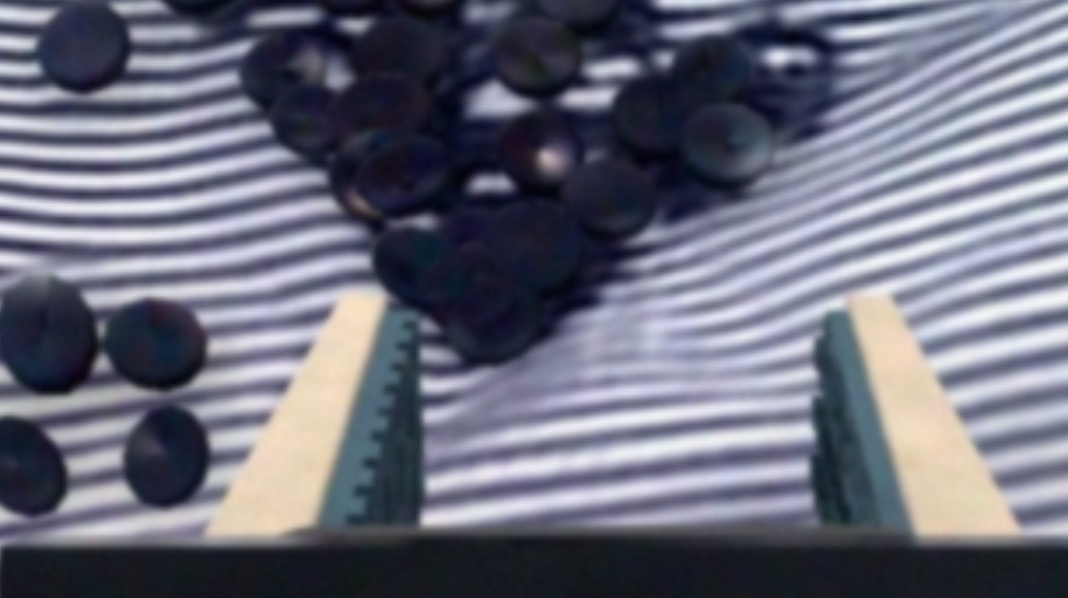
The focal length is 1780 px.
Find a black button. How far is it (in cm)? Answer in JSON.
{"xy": [89, 64], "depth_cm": 28.1}
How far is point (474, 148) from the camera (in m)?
0.273
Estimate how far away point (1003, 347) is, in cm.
23.8
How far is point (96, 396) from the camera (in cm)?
25.8
